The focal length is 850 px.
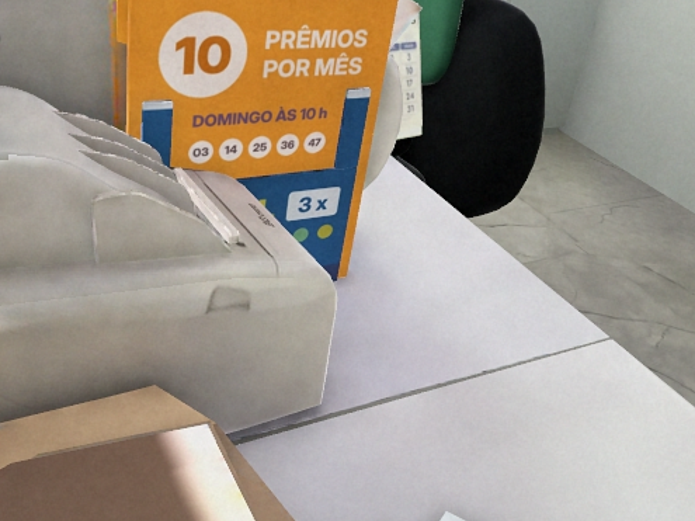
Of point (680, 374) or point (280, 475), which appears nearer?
point (280, 475)

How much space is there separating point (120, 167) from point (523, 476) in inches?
12.34

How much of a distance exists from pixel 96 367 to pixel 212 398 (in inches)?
3.08

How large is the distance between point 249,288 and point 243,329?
2.8 cm

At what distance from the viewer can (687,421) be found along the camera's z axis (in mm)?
614

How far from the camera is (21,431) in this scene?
0.424 meters

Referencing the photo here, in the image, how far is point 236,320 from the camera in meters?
0.491

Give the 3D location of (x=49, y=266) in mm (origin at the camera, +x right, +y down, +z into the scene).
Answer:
(-152, 3, 441)

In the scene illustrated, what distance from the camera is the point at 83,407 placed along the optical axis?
0.447 meters

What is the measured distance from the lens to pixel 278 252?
509mm

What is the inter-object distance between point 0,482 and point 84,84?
0.821 feet

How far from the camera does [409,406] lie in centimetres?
59.0

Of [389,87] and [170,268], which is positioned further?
[389,87]

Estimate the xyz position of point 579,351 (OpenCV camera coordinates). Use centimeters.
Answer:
(18.5, 7.3, 67.3)

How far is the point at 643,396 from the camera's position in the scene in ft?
2.078

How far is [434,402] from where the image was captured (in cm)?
59.7

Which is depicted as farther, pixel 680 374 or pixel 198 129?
pixel 680 374
